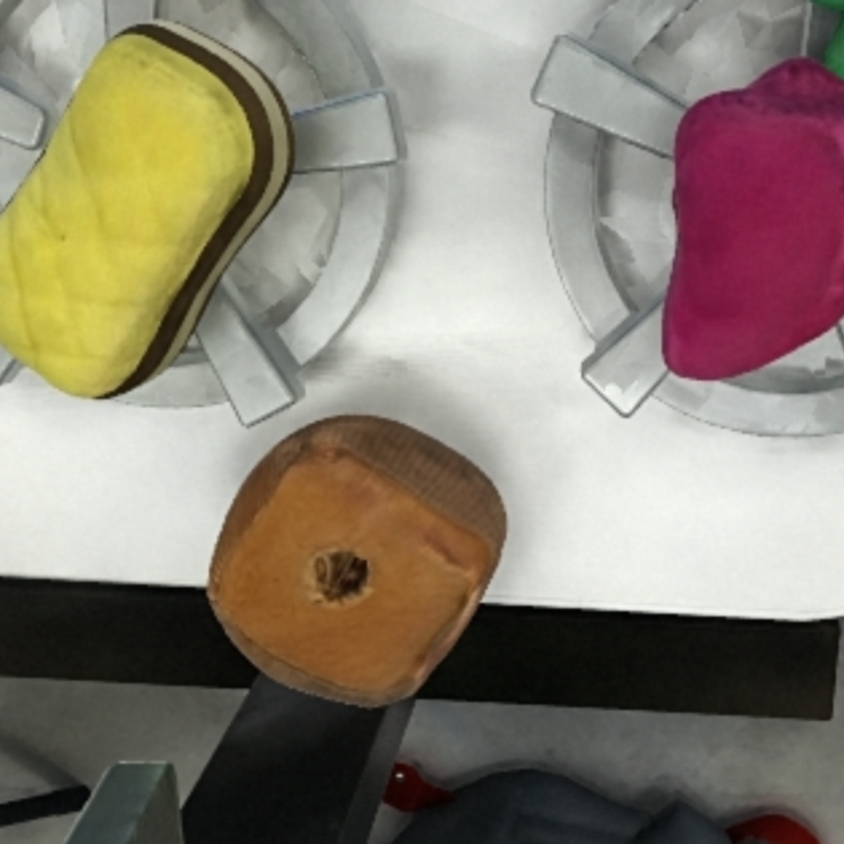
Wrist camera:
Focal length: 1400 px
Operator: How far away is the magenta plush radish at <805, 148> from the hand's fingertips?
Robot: 19.8 centimeters
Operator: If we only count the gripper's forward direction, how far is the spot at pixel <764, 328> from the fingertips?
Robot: 18.2 centimeters
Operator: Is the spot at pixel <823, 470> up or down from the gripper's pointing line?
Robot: Down
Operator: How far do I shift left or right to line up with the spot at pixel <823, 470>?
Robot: 7.5 centimeters to the right
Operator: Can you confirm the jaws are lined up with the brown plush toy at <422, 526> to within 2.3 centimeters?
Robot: No
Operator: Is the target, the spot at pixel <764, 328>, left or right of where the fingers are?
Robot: Right
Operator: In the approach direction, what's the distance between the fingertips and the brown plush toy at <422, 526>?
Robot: 19.5 centimeters
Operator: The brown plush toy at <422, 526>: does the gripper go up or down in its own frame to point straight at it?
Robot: Down
